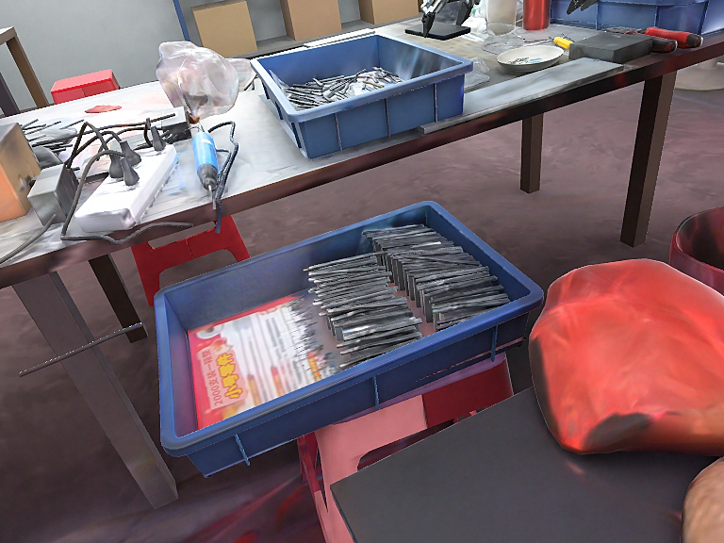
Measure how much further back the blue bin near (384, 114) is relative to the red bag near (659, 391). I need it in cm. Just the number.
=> 34.3
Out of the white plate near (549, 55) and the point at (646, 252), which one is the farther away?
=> point at (646, 252)
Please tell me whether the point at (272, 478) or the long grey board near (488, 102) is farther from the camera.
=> point at (272, 478)
